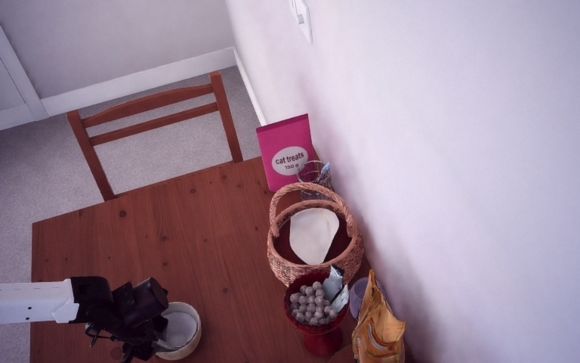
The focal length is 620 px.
The red glass footed bowl at (320, 340) has a depth from the camera of 1.21 meters.
Of the point at (174, 125) and the golden-brown bag at (376, 314), the shallower in depth is the golden-brown bag at (376, 314).
In camera coordinates, the chair at (173, 97) has a depth of 1.63 meters.
